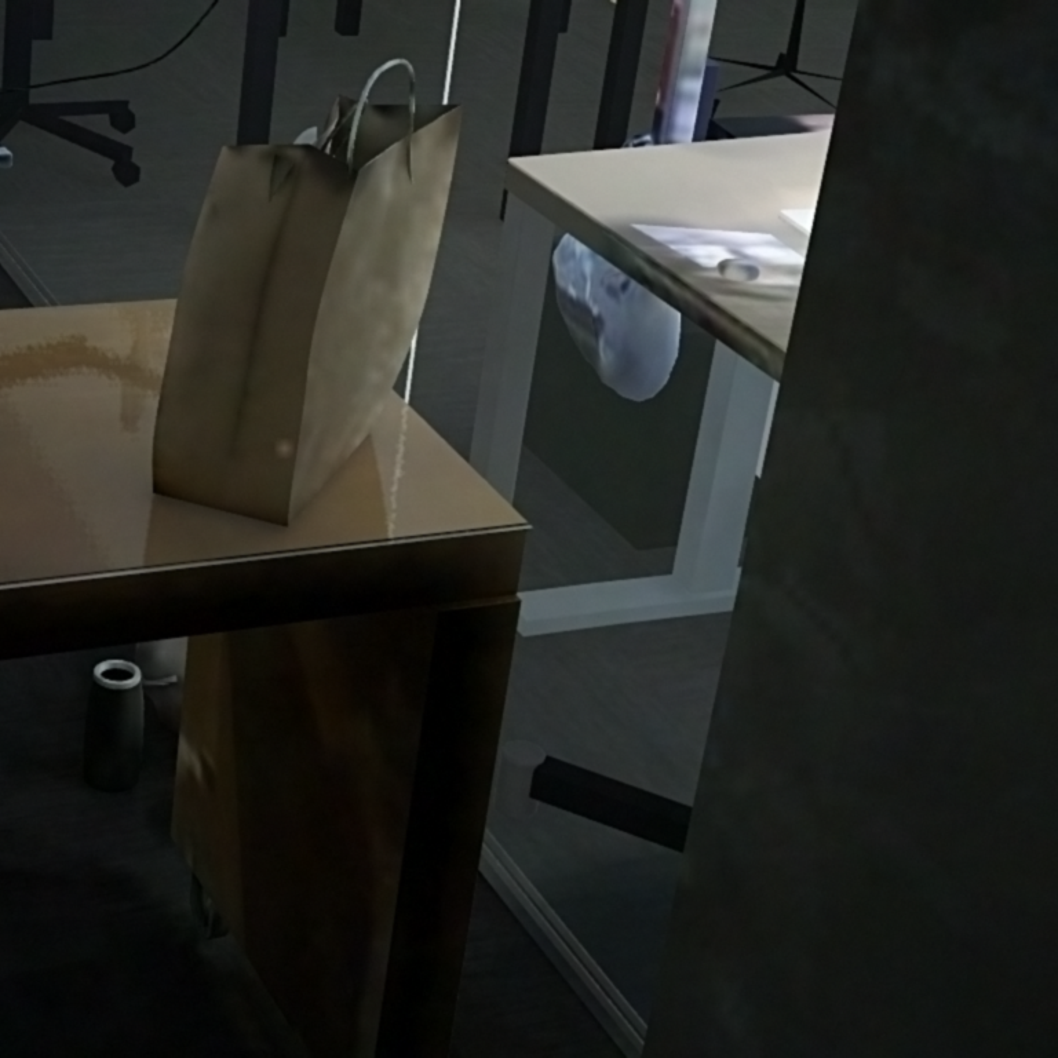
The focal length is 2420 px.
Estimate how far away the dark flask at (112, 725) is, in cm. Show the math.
Physical size ≈ 17.4 cm
Endpoints: (112, 660), (112, 792)
Size in pixels = 792 − 660 = 132 px
Depth = focal length × physical size ÷ size in pixels = 2420 × 17.4 ÷ 132 = 319.0 cm
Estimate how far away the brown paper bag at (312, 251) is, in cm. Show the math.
Physical size ≈ 37.2 cm
Endpoints: (247, 516), (351, 99)
Size in pixels = √((351 − 247)² + (516 − 99)²) = 430 px
Depth = focal length × physical size ÷ size in pixels = 2420 × 37.2 ÷ 430 = 209.4 cm
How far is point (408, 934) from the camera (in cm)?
234.7
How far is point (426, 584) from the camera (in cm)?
216.8
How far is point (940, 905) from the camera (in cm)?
208.7
